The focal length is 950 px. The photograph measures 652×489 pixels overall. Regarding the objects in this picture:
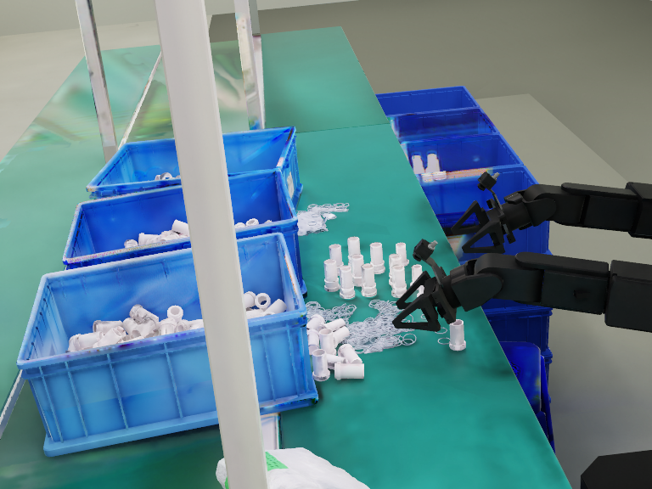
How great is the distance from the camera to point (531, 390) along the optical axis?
2.152 m

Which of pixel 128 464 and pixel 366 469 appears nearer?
pixel 366 469

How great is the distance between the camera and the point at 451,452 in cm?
142.3

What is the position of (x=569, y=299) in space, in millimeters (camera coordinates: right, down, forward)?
(397, 89, 1549)

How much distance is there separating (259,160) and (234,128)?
741 mm

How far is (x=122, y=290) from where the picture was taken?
1804 mm

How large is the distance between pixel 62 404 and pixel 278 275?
50.1cm

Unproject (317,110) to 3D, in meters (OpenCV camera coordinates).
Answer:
(-0.028, -0.462, 3.284)

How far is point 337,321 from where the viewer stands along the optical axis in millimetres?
1787

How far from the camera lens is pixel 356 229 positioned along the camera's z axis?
2.262 metres

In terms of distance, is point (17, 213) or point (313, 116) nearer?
point (17, 213)

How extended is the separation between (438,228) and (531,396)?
1.431 feet

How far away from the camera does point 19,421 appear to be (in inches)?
64.60

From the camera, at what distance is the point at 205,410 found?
156.1 cm

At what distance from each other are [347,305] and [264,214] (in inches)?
15.61

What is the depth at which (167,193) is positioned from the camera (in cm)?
214.7

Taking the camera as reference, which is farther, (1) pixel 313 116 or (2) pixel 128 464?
(1) pixel 313 116

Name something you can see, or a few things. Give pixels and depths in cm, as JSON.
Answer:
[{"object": "white fitting", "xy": [322, 374], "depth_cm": 163.7}]
